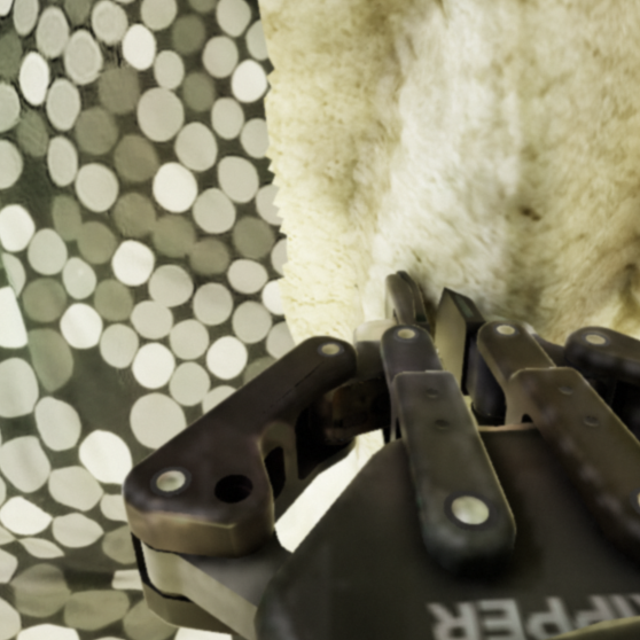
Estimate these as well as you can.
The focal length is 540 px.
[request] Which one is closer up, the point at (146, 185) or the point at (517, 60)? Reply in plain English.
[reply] I'd say the point at (517, 60).
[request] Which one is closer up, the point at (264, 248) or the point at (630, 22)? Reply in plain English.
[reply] I'd say the point at (630, 22).
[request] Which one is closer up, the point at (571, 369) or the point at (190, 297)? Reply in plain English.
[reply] I'd say the point at (571, 369).
